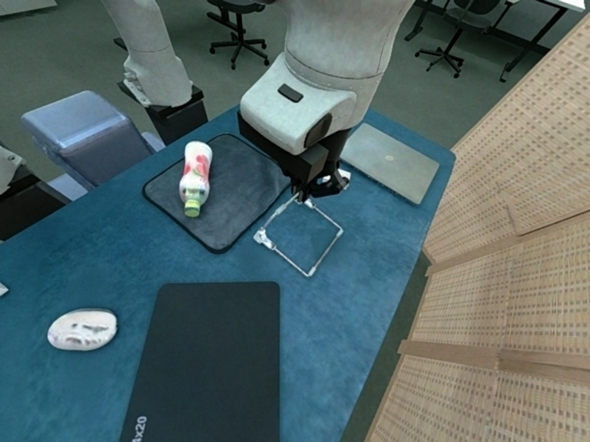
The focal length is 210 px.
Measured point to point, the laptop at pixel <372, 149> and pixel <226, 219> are five hundred ten millimetres apart.
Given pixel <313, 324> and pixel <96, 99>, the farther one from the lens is pixel <96, 99>.
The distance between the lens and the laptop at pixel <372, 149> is six hundred seventy-three millimetres.
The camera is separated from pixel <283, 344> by three hundred ninety-four millimetres.
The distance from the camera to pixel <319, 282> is four hundred fifty-nine millimetres.
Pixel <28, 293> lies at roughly three hundred eighty-five millimetres from the camera.
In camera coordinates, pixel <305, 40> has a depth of one hundred forty-five millimetres.
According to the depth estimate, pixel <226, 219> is four hundred ninety-nine millimetres from the camera.
